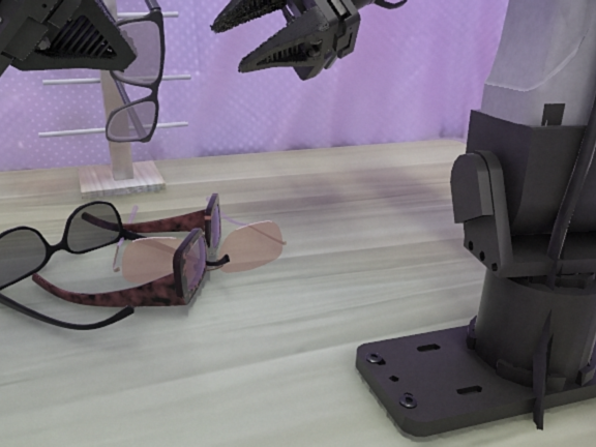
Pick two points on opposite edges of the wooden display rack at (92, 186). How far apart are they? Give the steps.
Real size ≈ 9.4 cm
Opposite edges: (78, 171), (154, 163)
Size in the image = sqrt((154 - 78)^2 + (171 - 163)^2) = 76 px
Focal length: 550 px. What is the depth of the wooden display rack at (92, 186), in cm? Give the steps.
Distance from the camera = focal length * real size / size in the image = 550 * 9.4 / 76 = 68.0 cm
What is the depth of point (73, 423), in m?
0.301
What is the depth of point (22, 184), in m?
0.664
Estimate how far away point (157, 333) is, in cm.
37.8
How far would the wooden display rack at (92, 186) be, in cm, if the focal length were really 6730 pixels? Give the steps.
Distance from the camera = focal length * real size / size in the image = 6730 * 9.4 / 76 = 832.4 cm
